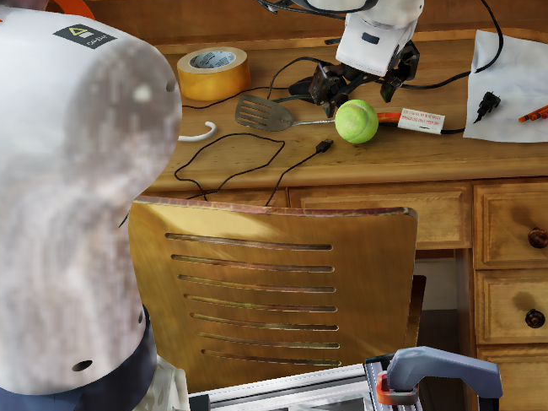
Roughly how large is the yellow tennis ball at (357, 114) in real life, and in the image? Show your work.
Real span ≈ 6.2 cm
Opposite edges: (357, 99), (357, 143)
Span in the image = 143 - 99 = 44 px
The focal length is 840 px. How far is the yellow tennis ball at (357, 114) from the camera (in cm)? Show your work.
Depth = focal length * real span / span in the image = 840 * 6.2 / 44 = 118.4 cm
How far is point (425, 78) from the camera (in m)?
1.414
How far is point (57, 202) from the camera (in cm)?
46.1
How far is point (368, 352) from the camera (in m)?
1.138
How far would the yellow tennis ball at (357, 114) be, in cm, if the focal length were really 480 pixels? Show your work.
Depth = focal length * real span / span in the image = 480 * 6.2 / 44 = 67.6 cm
